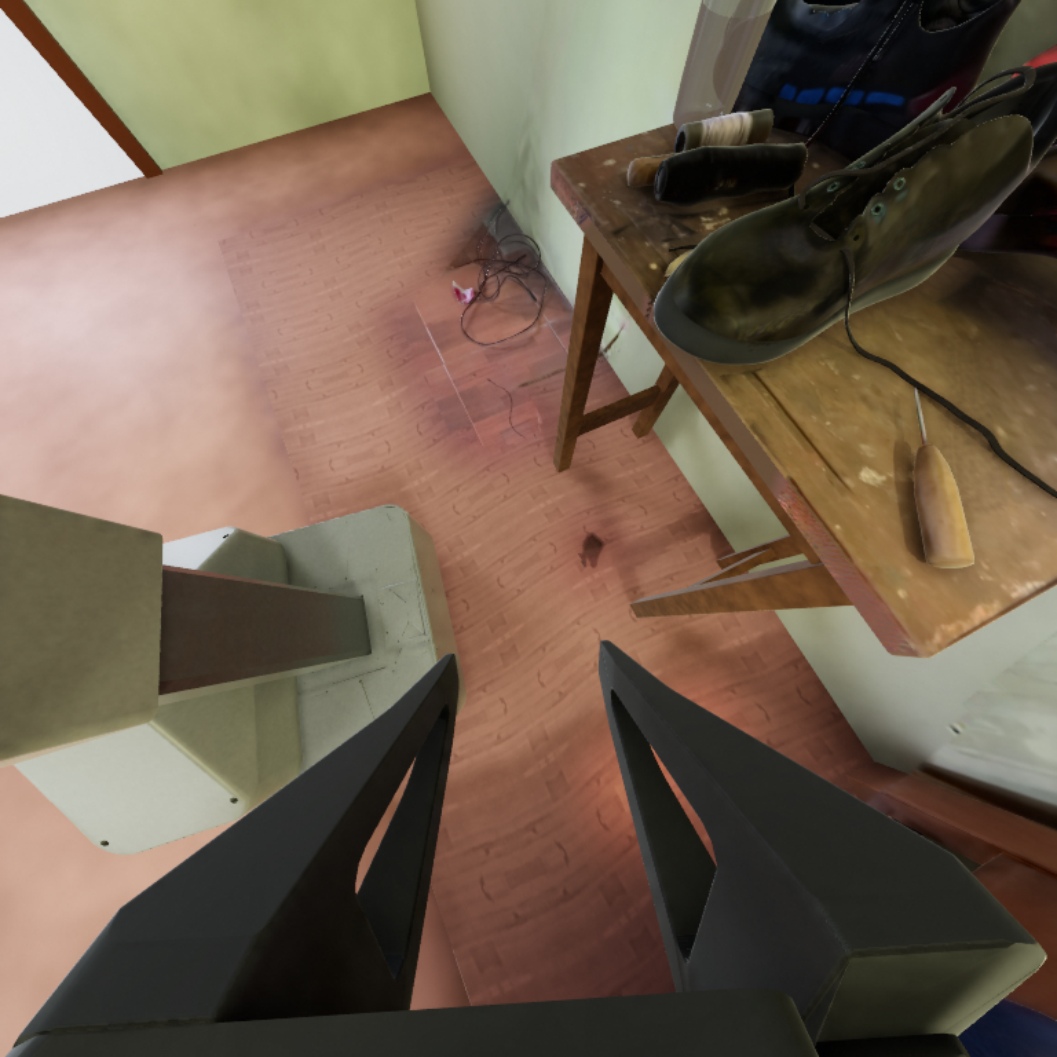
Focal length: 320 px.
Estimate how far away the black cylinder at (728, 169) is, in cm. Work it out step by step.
Actual span ≈ 15.0 cm
Opposite edges: (653, 183), (807, 156)
Span in the image = √((807 - 653)² + (183 - 156)²) = 156 px
Distance from the camera = focal length · actual span / span in the image = 320 · 15.0 / 156 = 30.8 cm
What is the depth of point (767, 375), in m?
0.279
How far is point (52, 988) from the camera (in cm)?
68.4
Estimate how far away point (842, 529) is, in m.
0.239
